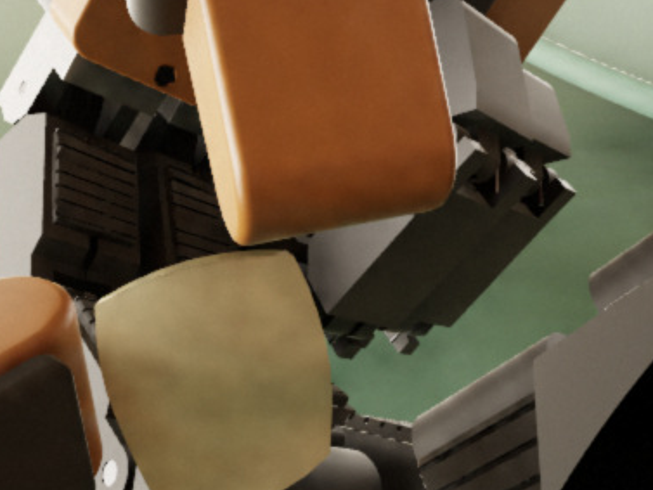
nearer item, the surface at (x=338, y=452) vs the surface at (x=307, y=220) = surface at (x=307, y=220)
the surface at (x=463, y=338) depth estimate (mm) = 257
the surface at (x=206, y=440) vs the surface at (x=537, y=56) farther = surface at (x=537, y=56)
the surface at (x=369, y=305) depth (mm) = 187
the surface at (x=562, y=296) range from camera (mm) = 273
